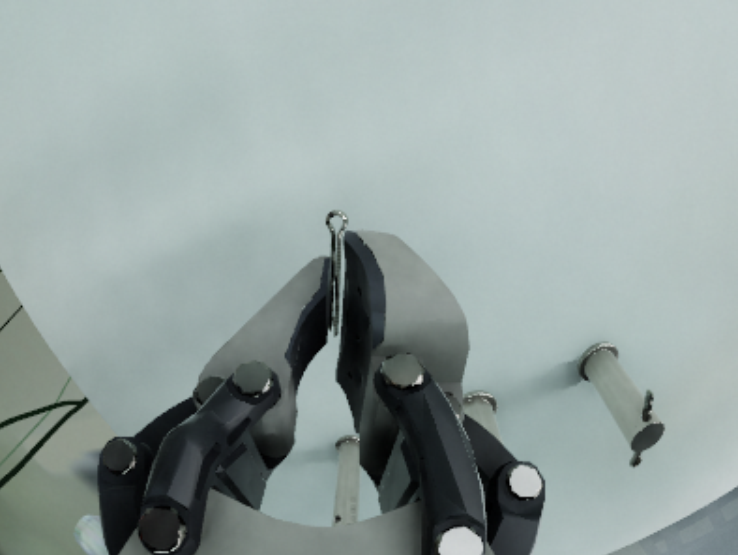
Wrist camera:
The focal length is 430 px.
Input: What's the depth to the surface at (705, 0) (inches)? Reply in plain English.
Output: Maybe 5.5 inches.
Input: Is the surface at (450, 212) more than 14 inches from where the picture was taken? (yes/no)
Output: no
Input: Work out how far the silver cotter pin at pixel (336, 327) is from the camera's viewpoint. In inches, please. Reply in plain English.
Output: Its depth is about 5.2 inches.
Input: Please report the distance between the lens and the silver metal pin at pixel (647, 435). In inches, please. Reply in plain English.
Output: It's roughly 6.5 inches from the lens.
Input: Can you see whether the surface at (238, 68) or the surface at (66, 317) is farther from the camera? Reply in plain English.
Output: The surface at (66, 317), it's more distant.
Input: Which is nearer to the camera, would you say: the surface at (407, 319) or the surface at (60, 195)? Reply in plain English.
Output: the surface at (407, 319)
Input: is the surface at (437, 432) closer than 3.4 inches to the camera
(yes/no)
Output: yes
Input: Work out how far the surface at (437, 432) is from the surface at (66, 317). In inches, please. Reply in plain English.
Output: approx 9.6 inches
